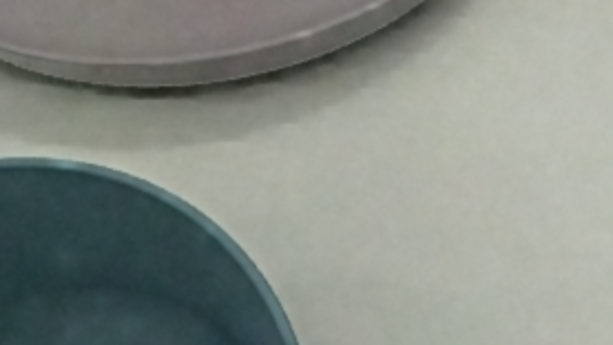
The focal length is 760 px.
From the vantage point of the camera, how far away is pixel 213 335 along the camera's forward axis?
0.553 ft

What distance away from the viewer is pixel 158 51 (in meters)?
0.270

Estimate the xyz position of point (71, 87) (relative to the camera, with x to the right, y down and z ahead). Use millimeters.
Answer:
(-81, -29, 270)

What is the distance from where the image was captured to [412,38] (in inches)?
10.46

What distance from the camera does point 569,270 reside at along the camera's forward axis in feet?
0.686

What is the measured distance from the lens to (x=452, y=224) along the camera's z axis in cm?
22.2

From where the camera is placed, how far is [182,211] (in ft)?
0.428

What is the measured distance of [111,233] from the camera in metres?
0.153

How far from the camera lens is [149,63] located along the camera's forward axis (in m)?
0.240

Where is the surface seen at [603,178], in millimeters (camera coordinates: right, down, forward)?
(88, 2, 225)

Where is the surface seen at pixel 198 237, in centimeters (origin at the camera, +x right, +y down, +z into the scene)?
(-1.9, 1.2, 13.4)

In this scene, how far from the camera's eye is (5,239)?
15.7 centimetres
